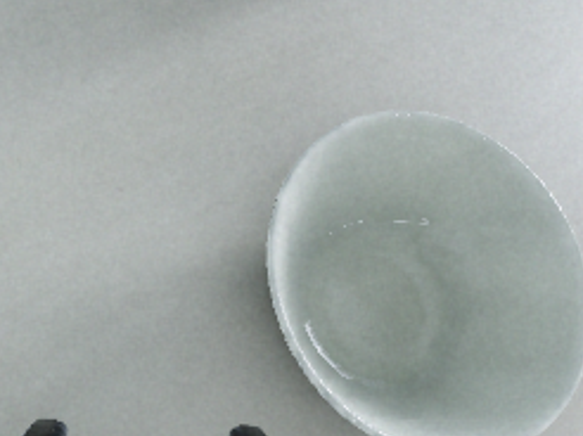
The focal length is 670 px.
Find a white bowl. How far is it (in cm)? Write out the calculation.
Location: (484, 268)
Edges: (294, 353), (566, 217)
Apparent size = √((566 - 294)² + (353 - 217)²) = 304 px
Physical size ≈ 12.0 cm
Depth = focal length · physical size / apparent size = 670 · 12.0 / 304 = 26.4 cm
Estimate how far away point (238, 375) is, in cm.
27.1
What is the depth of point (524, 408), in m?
0.249
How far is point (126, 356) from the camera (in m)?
0.261
